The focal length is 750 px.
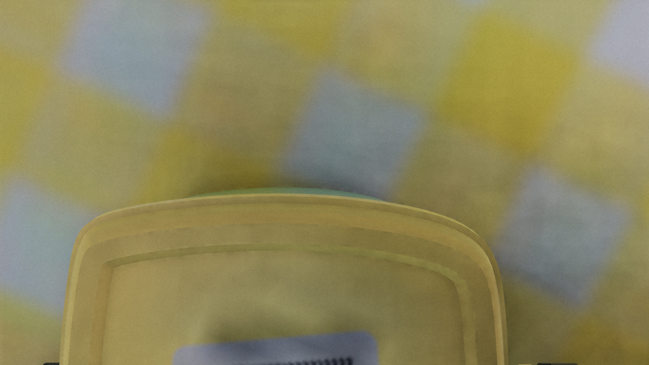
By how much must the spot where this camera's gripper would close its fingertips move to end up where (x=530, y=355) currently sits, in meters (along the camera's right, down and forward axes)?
(0.053, -0.001, 0.032)

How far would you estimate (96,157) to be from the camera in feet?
0.568

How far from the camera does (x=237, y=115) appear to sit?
0.172m

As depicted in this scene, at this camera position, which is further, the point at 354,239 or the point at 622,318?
the point at 622,318

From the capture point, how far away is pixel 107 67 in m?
0.170

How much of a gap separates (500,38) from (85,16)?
3.68 inches

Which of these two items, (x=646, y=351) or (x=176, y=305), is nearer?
(x=176, y=305)

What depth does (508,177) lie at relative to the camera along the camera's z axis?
0.574 feet

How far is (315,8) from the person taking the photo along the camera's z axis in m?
0.169

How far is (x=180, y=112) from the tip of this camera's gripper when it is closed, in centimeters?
7.0

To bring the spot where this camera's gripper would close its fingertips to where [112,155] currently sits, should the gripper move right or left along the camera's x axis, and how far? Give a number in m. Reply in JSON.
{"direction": "left", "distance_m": 0.047}

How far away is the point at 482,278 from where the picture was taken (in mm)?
110

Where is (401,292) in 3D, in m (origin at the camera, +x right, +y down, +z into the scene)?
(0.012, 0.016, 0.112)

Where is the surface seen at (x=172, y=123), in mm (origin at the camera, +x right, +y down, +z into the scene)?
(-35, -13, 172)

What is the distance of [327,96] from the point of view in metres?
0.172

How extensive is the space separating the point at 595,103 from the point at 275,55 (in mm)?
74

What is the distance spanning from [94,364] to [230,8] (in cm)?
8.8

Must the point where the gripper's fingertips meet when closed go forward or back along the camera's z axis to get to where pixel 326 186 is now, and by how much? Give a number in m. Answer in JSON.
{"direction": "forward", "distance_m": 0.025}

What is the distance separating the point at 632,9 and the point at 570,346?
8.0 cm

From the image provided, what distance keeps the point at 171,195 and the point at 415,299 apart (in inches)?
3.18

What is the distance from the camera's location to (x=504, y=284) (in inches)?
7.05

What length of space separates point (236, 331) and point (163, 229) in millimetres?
19

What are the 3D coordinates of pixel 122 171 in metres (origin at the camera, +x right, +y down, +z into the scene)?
(-0.047, -0.003, 0.174)

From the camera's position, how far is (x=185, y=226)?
0.356ft

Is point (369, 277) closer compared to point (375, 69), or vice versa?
point (369, 277)
